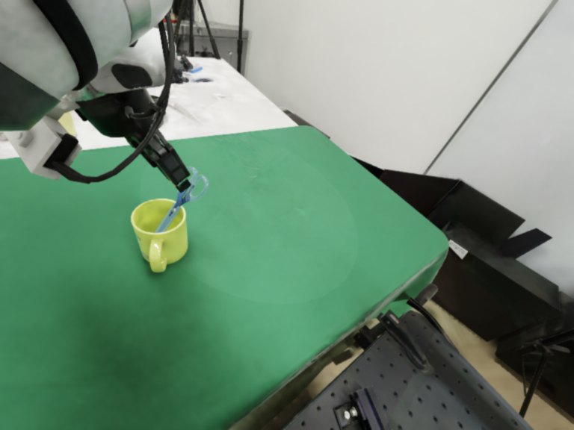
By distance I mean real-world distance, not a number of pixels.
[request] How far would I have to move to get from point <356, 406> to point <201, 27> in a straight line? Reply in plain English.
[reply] It's about 2125 millimeters.
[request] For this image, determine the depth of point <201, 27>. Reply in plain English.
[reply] Around 1663 millimeters.
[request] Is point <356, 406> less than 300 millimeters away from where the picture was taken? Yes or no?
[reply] no
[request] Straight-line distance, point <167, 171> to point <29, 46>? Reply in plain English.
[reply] Straight line: 204 millimeters.
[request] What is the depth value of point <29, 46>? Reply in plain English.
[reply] Roughly 118 millimeters from the viewpoint.
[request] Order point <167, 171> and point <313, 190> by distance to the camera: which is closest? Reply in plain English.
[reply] The closer one is point <167, 171>.
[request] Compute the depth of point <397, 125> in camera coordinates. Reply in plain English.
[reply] Looks like 1476 millimeters.
